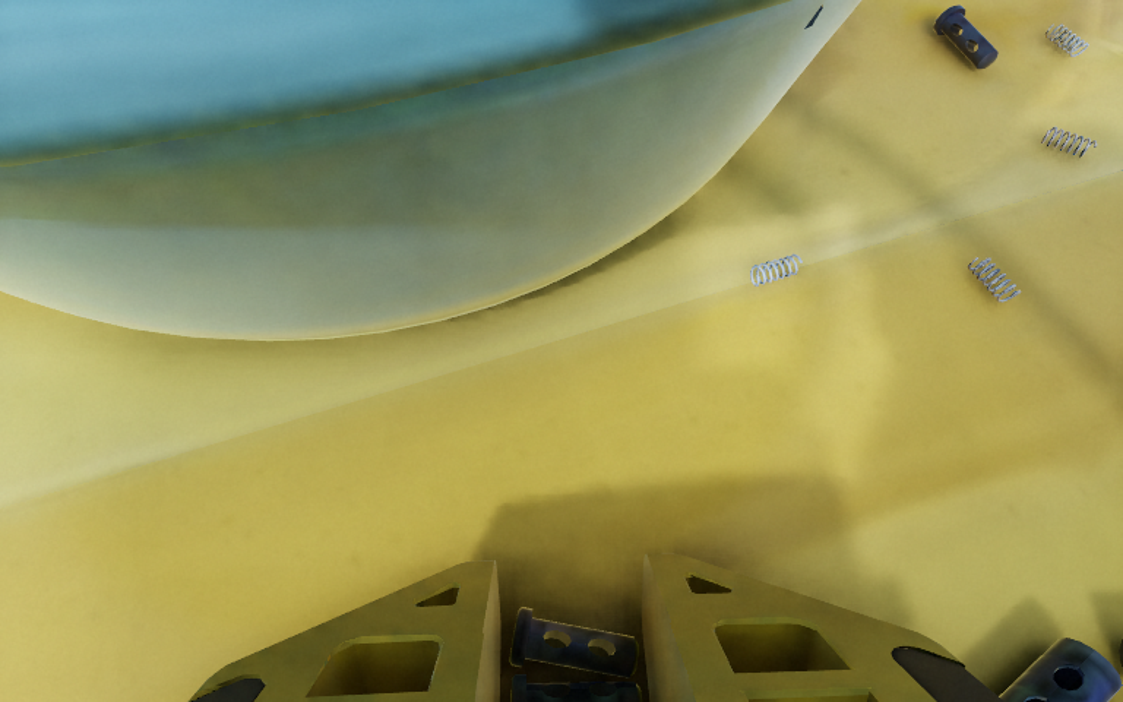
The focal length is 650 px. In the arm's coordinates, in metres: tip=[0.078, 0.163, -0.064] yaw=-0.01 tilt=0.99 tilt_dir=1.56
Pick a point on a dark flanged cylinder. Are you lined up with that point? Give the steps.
Dark flanged cylinder: at (954, 16)
Where the gripper would land if lowered straight down: (570, 588)
Gap right in the picture ~ 0.100 m
Gap up in the picture ~ 0.129 m
Picture right, in the arm's axes = (cos(yaw), sin(yaw)) = (cos(-0.01), sin(-0.01)) = (1.000, -0.010)
Picture up, in the arm's axes = (-sin(yaw), cos(yaw)) = (0.010, 1.000)
Move = gap right * picture right + gap up * picture up = 0.100 * (1.000, -0.010) + 0.129 * (0.010, 1.000) = (0.101, 0.128) m
New position = tip + move = (0.078, 0.163) + (0.101, 0.128) = (0.179, 0.291) m
Length of the move = sqrt(0.101**2 + 0.128**2) = 0.163 m
Lined up (within 0.02 m)? 0.163 >= 0.02, so no
